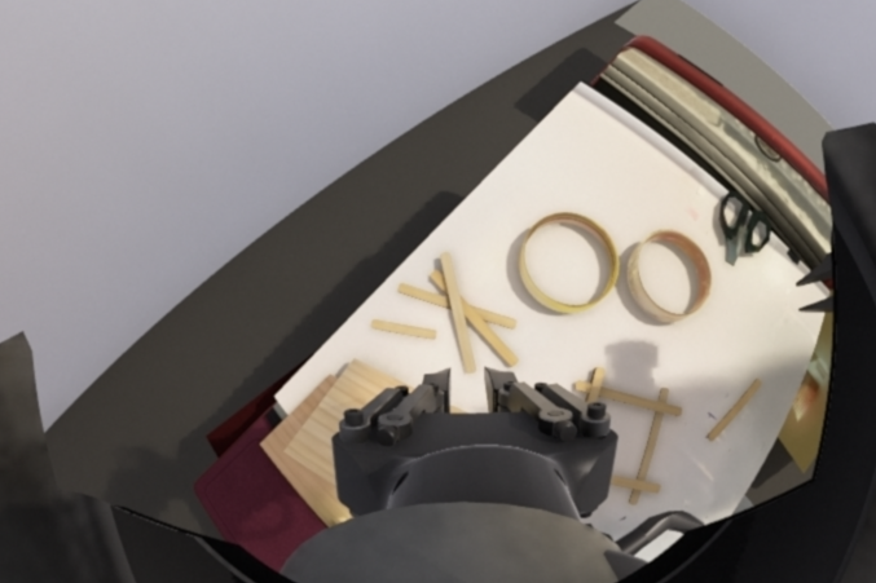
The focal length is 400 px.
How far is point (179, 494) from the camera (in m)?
0.86
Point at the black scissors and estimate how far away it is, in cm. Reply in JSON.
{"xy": [731, 241], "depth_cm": 36.0}
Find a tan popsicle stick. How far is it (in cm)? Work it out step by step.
Location: (457, 305)
Edge pixels: (444, 252), (471, 373)
Size in pixels = √((471 − 444)² + (373 − 252)²) = 124 px
Physical size ≈ 11.2 cm
Depth = focal length × physical size / size in pixels = 400 × 11.2 / 124 = 36.1 cm
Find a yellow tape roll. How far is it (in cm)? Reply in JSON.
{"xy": [610, 248], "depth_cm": 35.8}
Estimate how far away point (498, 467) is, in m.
0.08
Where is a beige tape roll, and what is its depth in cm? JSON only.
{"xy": [701, 263], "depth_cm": 34.1}
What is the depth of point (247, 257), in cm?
116.8
